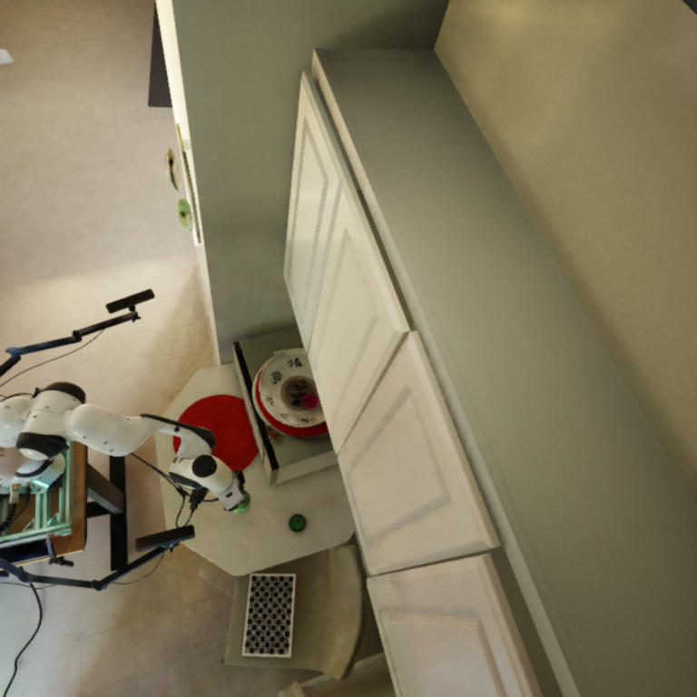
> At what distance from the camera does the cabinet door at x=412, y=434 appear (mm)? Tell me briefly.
Close to 809 mm.
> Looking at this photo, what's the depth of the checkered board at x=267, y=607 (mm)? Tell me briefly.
Looks like 1978 mm.
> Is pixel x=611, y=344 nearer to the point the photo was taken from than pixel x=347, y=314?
Yes.
